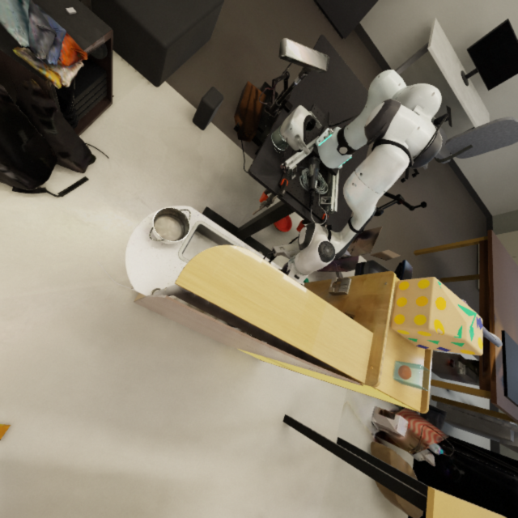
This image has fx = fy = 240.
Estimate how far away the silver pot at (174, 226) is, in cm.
86.5
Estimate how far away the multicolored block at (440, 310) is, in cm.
80.0
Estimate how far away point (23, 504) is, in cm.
96.5
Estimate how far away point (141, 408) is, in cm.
122.9
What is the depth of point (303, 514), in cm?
158.8
